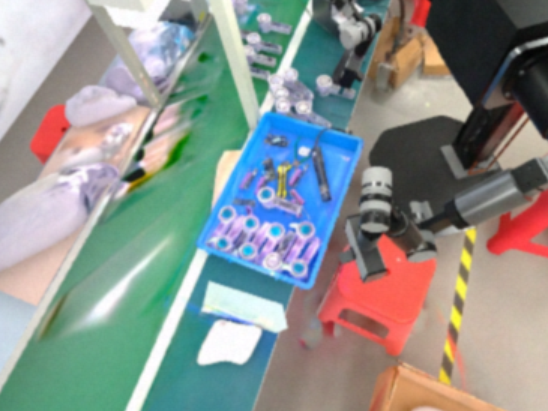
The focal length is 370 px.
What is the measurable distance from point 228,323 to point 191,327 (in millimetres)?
129

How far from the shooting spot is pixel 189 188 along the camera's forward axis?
1.333 m

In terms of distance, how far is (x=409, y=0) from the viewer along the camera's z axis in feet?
8.443

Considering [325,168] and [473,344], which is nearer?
[325,168]

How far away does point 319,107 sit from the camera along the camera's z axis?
1.404 metres

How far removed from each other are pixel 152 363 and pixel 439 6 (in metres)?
1.306

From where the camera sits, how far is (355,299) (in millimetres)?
1325

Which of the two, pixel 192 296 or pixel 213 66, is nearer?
pixel 192 296

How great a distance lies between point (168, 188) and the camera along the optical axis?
1.343m

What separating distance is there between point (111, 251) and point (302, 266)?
66.5cm

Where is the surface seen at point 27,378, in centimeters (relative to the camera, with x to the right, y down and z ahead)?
(-75.5, 53.1, 112.0)

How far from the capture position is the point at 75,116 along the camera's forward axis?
4.738ft

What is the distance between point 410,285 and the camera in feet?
4.339

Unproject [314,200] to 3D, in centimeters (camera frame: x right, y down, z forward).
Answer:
(13.5, -1.7, 124.2)

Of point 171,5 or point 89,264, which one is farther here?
point 171,5

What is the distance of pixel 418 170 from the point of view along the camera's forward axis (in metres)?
1.672

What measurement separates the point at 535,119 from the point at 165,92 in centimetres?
127.5
